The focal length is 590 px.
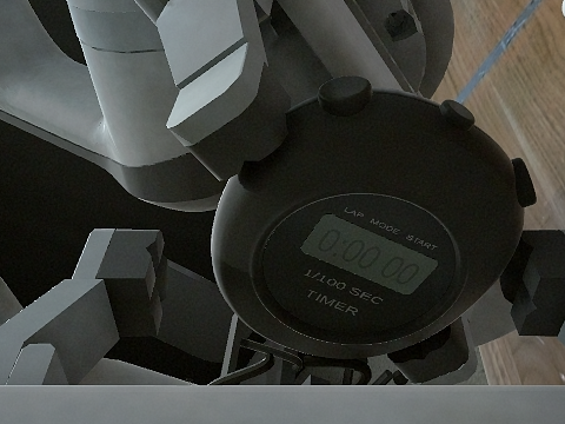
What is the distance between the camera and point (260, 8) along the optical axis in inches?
4.99

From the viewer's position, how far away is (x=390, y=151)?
0.349 ft

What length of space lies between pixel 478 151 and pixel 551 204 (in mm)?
378

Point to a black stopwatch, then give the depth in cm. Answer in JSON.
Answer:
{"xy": [317, 240], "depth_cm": 11.9}

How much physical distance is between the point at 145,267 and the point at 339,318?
0.045 m

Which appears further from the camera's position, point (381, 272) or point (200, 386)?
point (381, 272)

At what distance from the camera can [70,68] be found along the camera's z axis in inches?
16.04

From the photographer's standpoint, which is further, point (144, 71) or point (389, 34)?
point (144, 71)

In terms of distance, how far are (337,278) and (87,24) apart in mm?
214

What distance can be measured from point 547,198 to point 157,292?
40.1 centimetres

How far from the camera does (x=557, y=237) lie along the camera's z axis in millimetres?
125

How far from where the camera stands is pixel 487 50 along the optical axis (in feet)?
2.106

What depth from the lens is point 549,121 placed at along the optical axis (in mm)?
489

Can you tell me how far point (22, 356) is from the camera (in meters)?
0.100

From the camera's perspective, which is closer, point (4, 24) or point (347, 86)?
point (347, 86)

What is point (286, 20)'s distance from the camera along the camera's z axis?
0.477ft

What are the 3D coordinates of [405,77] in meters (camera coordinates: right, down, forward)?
(0.044, -0.048, 0.209)

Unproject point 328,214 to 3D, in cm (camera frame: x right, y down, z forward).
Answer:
(0.9, 0.1, 11.5)
